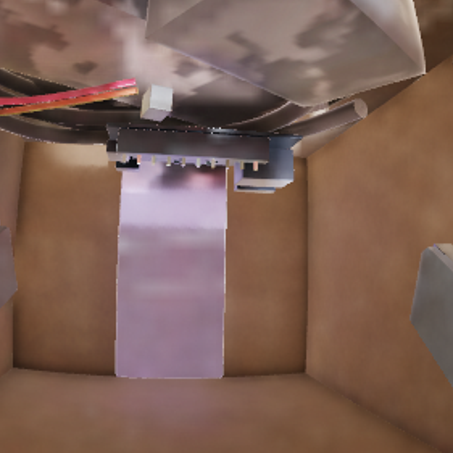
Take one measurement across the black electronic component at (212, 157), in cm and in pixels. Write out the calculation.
Real span ≈ 6.9 cm
Endpoints: (106, 150), (293, 164)
Span in the image = √((293 - 106)² + (164 - 150)²) = 188 px
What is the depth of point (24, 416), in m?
0.168
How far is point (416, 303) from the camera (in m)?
0.073
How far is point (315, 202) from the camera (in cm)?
29.3
